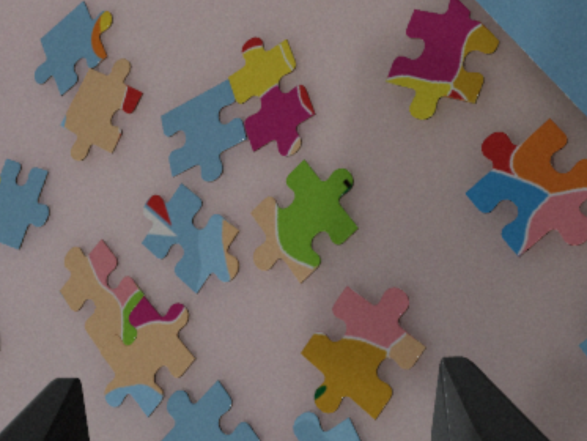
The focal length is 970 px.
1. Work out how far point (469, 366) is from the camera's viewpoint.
10.4 cm or so.
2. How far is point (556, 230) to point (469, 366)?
Best guess: 13.3 cm.
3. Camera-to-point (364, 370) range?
Somewhere near 24.4 cm.
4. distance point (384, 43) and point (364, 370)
Around 9.0 cm.
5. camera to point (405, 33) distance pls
About 26.5 cm.
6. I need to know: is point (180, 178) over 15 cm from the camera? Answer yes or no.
yes
